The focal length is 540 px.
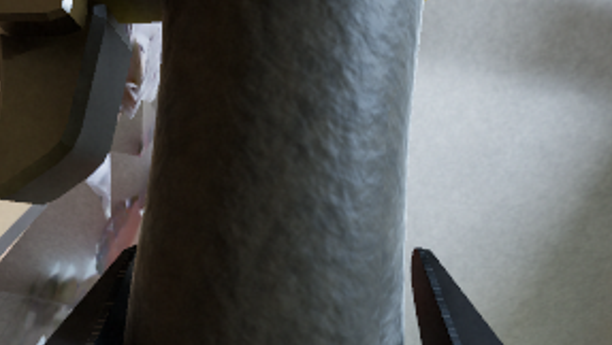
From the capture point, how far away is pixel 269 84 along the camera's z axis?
6.5 cm

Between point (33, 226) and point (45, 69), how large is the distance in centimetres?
176.6

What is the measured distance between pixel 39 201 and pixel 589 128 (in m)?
1.968

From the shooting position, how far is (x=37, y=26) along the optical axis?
69 mm

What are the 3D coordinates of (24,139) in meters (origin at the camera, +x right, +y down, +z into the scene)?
(-0.038, -0.004, 0.071)

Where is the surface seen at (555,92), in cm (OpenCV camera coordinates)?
(79.3, -25.5, 173.0)

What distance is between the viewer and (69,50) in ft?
0.239

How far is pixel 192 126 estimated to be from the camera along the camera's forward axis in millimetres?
67

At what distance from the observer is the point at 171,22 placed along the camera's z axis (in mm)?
74

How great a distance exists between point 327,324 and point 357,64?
3.2cm

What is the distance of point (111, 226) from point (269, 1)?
165.9 cm

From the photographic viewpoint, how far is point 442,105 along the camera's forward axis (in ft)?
5.839

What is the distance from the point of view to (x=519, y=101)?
5.753 ft

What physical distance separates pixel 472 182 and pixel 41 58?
1.959 m

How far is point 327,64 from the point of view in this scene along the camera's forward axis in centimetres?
6.6

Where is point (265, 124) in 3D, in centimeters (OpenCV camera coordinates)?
(-0.5, -0.6, 6.5)

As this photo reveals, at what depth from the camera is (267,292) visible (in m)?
0.062

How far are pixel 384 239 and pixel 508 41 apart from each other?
5.726 feet
